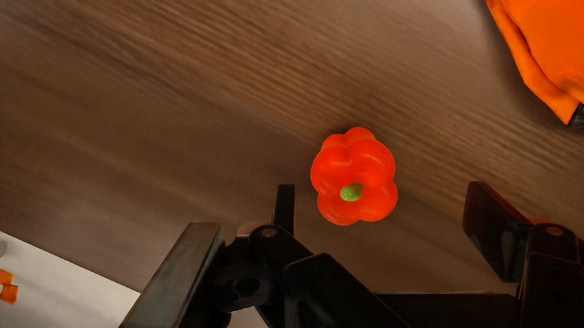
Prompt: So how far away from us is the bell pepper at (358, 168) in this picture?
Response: approx. 20.5 centimeters

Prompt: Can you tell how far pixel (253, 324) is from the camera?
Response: approx. 30.6 centimeters

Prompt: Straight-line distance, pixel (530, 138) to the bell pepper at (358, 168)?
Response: approx. 12.8 centimeters

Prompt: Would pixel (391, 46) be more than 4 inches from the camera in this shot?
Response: yes

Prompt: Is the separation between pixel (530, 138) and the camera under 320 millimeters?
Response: yes

